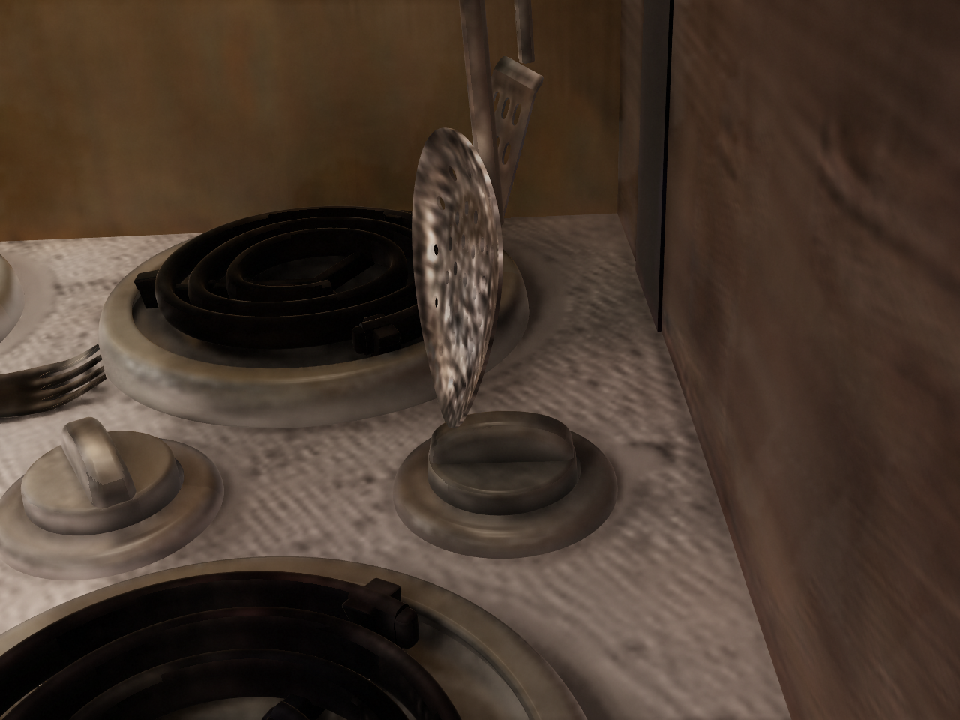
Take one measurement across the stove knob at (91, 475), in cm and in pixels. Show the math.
True size ~ 3.5 cm
Edges: (21, 493), (173, 455)
Size in pixels = sqrt((173 - 21)**2 + (493 - 455)**2) = 157 px
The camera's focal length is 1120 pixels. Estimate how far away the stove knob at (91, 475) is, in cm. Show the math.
Distance from the camera = focal length * true size / size in pixels = 1120 * 3.5 / 157 = 25.0 cm
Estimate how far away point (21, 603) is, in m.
0.243
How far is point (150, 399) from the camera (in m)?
0.313
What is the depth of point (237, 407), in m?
0.302
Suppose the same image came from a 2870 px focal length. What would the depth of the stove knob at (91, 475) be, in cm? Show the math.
Distance from the camera = focal length * true size / size in pixels = 2870 * 3.5 / 157 = 64.0 cm
